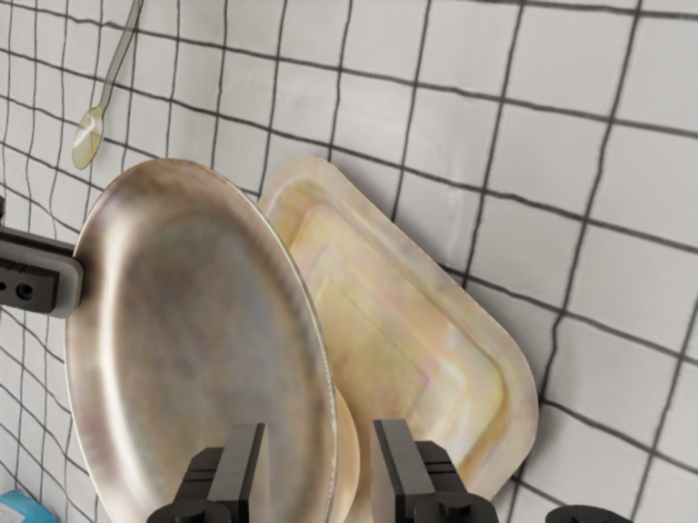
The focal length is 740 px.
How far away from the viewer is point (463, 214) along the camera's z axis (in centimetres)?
32.5

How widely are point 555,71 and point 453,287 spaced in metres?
0.094

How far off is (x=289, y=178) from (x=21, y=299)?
0.506 ft

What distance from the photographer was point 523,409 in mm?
293

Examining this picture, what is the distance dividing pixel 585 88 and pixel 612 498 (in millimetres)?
158

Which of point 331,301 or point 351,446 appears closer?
point 351,446

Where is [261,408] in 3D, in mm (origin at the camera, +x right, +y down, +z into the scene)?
(-26, 43, 219)

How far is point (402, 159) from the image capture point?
34.7 cm

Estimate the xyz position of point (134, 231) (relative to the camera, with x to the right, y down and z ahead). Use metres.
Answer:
(-0.073, -0.010, 0.254)

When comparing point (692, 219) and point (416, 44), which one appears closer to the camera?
point (692, 219)

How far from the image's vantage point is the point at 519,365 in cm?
29.1

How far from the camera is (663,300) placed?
269mm

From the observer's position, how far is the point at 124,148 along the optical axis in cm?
50.8

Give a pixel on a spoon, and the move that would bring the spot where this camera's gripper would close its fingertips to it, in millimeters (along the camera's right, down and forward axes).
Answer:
(91,140), offset (-178, -130, 382)

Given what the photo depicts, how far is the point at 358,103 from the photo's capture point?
361 mm

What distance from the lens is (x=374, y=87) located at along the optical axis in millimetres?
352

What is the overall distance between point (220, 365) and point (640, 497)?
0.168 m

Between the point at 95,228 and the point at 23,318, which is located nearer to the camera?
the point at 95,228
